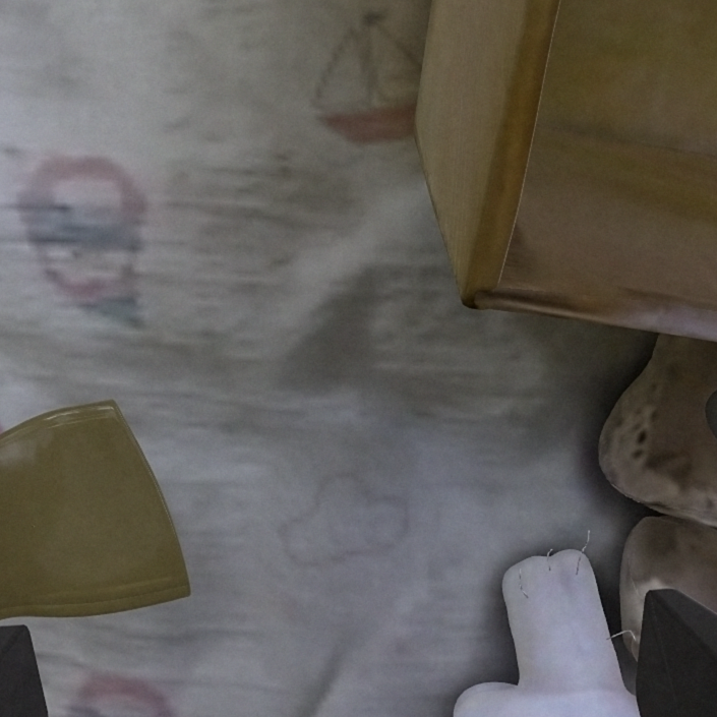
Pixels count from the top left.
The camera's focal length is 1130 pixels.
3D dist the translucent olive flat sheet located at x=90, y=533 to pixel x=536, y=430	0.08 meters
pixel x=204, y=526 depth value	0.21 meters
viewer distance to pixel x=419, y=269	0.20 meters
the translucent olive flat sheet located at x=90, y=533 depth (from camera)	0.20 meters
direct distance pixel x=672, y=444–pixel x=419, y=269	0.05 meters
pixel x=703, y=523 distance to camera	0.20 meters
